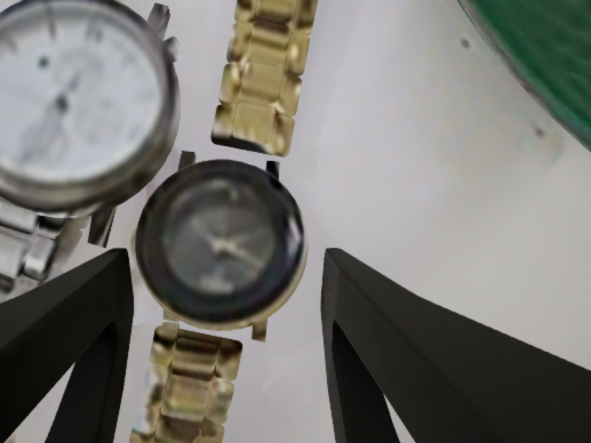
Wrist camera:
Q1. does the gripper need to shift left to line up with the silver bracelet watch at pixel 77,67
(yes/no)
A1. yes

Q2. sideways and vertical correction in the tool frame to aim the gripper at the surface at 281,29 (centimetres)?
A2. right: 1 centimetre and up: 4 centimetres

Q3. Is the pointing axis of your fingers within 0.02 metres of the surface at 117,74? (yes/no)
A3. no

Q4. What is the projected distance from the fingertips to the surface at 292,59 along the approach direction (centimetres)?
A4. 2 centimetres

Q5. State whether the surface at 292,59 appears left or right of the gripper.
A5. right

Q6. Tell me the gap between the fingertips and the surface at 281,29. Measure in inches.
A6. 2 inches

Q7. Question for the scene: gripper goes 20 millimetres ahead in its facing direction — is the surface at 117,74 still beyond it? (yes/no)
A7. no

